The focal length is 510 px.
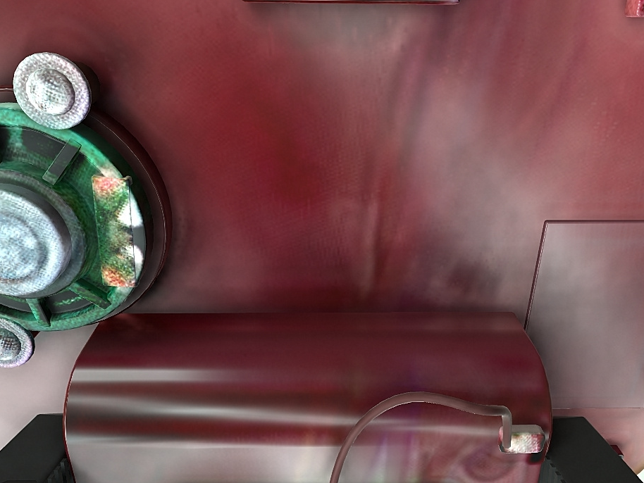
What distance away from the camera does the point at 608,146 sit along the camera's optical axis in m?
0.063

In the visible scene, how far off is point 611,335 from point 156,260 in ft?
0.211

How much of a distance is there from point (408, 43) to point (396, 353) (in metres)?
0.037

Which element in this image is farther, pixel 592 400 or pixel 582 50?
pixel 592 400

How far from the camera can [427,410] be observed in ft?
0.199

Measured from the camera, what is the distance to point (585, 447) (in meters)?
0.062

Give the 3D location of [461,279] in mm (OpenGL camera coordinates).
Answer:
(19, -5, -70)

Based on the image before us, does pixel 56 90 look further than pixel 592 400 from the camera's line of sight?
No

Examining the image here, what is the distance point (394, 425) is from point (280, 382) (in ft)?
0.047

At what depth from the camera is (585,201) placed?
0.217 feet

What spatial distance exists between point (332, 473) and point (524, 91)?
0.166ft

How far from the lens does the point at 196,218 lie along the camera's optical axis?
0.066 meters

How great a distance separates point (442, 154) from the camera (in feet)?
0.208

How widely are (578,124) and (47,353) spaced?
0.078 m

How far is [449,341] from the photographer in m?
0.067

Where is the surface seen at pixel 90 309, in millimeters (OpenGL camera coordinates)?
(-29, -9, -65)

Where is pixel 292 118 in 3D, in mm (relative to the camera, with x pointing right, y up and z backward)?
(-4, 15, -61)

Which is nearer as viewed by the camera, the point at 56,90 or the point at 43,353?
the point at 56,90

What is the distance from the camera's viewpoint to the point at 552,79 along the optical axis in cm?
6.0

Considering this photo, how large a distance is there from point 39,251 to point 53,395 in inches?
1.25

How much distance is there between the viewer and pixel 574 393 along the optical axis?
3.07 inches
